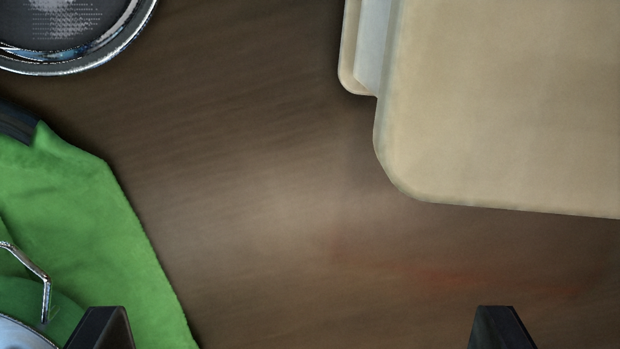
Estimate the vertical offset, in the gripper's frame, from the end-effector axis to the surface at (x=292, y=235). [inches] 0.8 inches down
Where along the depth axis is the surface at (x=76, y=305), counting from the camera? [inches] approximately 7.0 inches
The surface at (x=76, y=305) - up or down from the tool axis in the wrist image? down
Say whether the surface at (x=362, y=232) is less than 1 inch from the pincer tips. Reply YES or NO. NO
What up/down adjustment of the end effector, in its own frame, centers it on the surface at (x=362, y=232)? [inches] 0.7 inches down
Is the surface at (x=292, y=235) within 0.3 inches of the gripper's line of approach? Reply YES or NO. NO
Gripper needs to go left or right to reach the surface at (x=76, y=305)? left
